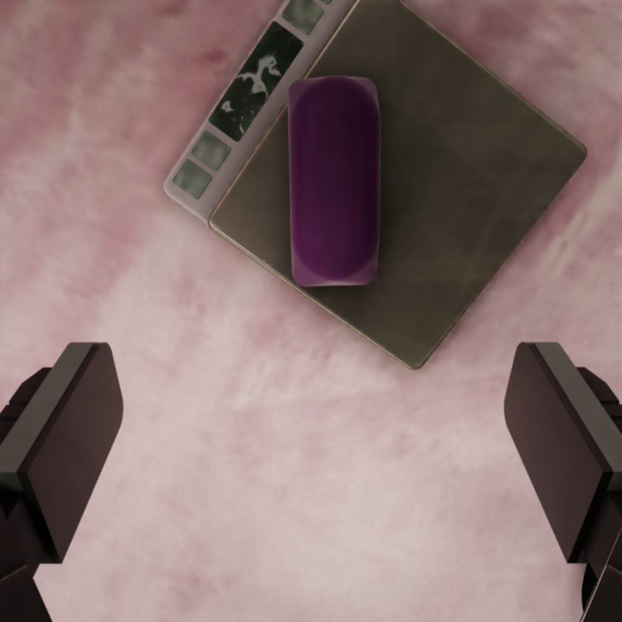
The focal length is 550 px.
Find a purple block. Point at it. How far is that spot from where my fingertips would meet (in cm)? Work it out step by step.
Where the fingertips would meet: at (314, 359), depth ≈ 12.3 cm
Purple block: at (331, 113), depth ≈ 14.4 cm
Ahead = object depth − fingertip depth = 14.4 − 12.3 = 2.1 cm
Right of the fingertips ≈ 0.5 cm
Down from the fingertips ≈ -6.3 cm
Straight-line distance = √(ahead² + right² + down²) = √(2.1² + 0.5² + (-6.3)²) = 6.7 cm
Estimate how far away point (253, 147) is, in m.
0.193
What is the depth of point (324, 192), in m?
0.147
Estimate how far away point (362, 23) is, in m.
0.180
